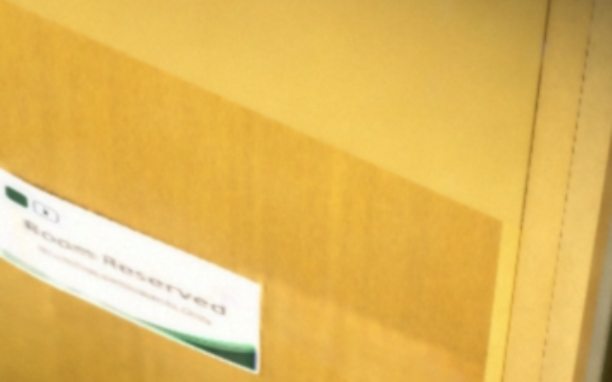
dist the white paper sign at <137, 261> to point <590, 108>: 1.04 m
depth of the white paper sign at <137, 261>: 4.43 m
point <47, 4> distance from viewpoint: 3.77 m
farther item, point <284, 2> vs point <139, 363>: point <139, 363>
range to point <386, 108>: 3.64 m
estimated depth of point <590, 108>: 3.48 m
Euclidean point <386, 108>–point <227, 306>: 0.82 m
